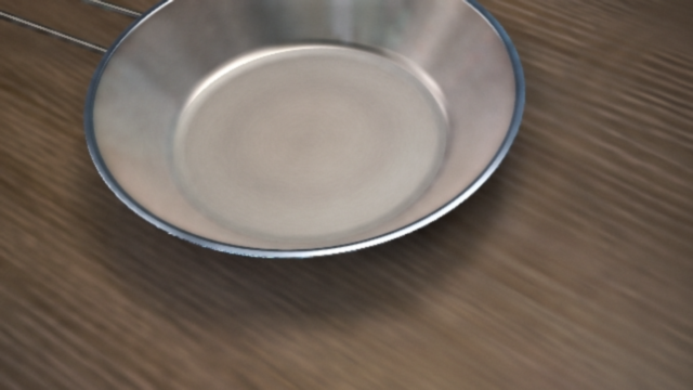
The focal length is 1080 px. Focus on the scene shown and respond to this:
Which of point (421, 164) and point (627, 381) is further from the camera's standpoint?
point (421, 164)

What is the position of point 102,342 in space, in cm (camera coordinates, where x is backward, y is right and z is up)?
(-30.2, -6.8, -4.1)

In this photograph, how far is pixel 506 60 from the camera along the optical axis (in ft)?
1.111

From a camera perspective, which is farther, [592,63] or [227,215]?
[592,63]

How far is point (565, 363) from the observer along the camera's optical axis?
0.947 ft

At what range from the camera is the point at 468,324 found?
29.9 centimetres

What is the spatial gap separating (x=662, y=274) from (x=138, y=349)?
149 mm

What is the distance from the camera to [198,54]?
371 mm

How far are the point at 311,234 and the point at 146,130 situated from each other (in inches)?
2.64

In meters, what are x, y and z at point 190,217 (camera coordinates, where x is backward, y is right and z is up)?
(-0.320, -0.046, -0.007)

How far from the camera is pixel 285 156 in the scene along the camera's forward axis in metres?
0.346

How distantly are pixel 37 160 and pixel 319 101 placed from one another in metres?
0.095

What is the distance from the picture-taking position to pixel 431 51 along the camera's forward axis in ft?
1.197

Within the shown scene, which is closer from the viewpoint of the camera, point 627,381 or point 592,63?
point 627,381

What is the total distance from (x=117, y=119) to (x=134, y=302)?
62 mm

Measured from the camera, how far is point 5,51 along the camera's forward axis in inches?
15.48

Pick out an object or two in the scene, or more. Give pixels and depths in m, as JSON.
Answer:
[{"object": "metal pan", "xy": [321, 95], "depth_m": 0.364}]

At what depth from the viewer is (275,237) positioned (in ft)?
1.059
